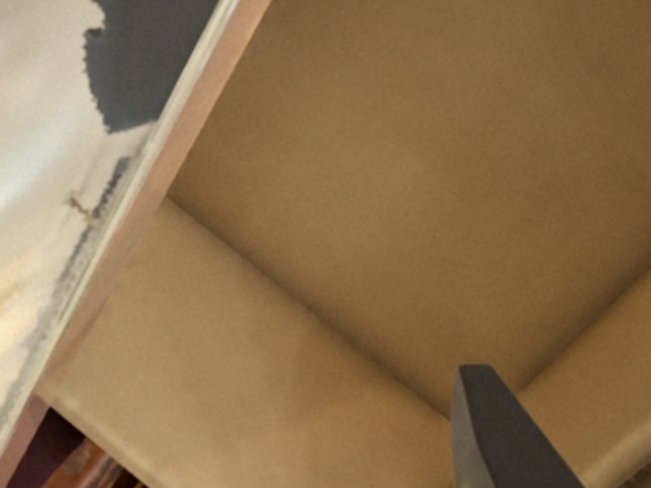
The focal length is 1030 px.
### I want the one farther from the camera, the spot at (568, 109) or the spot at (113, 116).
the spot at (568, 109)

### Camera-to-spot at (543, 72) range? Round it.
about 36 cm

### Depth-wise, which is further back, the spot at (617, 386) or the spot at (171, 10)?
the spot at (617, 386)

### Quick check: how far is the spot at (617, 386) from the spot at (171, 10)? Round it.
about 19 cm

### Where along the depth axis is the spot at (611, 293), counting from the camera? Round it.
about 39 cm

### What's the distance to the spot at (141, 415) from the camera position? Round it.
about 38 cm

### Tell me how far it is between the spot at (568, 109) and the spot at (113, 116). Round it.
about 21 cm

